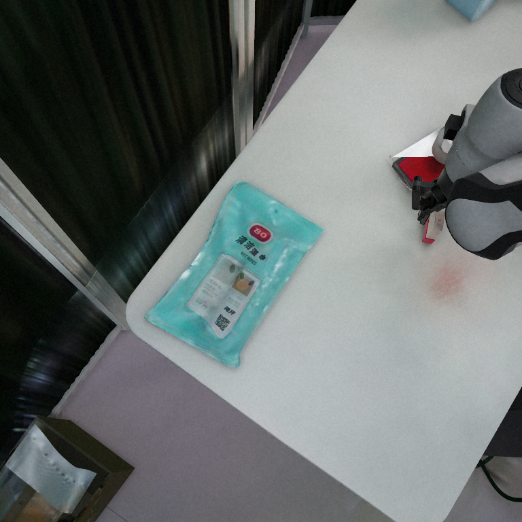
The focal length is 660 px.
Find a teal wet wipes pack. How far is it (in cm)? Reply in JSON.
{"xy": [228, 265], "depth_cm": 104.6}
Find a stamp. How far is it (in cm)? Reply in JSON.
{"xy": [431, 227], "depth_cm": 104.4}
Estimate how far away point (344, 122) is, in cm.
114.5
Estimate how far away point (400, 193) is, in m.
1.112
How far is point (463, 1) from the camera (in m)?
1.181
